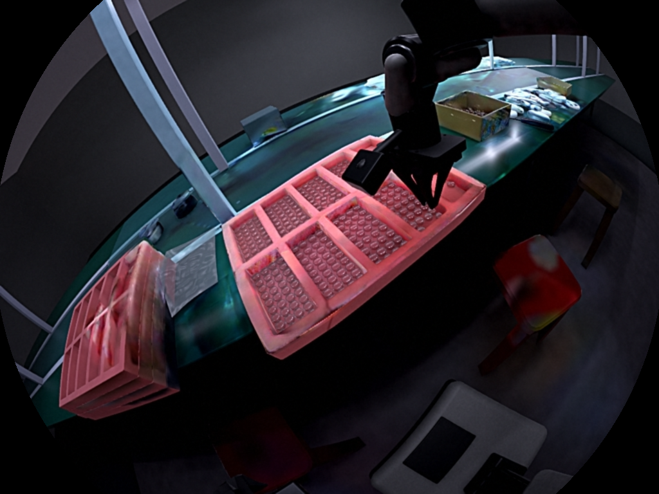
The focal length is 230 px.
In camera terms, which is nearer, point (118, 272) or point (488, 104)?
point (118, 272)

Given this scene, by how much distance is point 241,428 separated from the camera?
0.484m

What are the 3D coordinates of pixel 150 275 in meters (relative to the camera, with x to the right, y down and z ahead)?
(-0.359, 0.057, 0.363)

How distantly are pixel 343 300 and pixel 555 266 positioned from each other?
735 millimetres

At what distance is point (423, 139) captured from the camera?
0.724 feet

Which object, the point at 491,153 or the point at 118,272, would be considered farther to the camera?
the point at 491,153

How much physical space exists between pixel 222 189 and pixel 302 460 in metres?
0.806

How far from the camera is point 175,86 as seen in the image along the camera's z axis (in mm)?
481

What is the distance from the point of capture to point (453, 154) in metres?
0.230

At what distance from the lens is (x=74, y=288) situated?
29.56 inches

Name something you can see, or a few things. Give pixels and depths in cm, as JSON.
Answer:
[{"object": "dark red stool", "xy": [269, 456], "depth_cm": 41.8}, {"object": "pale upright post", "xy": [143, 91], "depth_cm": 23.6}, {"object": "grey box", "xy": [257, 123], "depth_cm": 72.1}]

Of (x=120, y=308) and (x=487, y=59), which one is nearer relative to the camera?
(x=120, y=308)

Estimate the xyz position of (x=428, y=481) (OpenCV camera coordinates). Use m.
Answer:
(0.305, 0.725, 0.399)

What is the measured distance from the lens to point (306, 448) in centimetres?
43.0

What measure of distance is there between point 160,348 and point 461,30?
535 millimetres

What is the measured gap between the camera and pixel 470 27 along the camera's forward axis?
0.088m

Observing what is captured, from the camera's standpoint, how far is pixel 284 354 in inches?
10.36

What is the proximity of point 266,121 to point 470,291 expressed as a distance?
98.7 cm
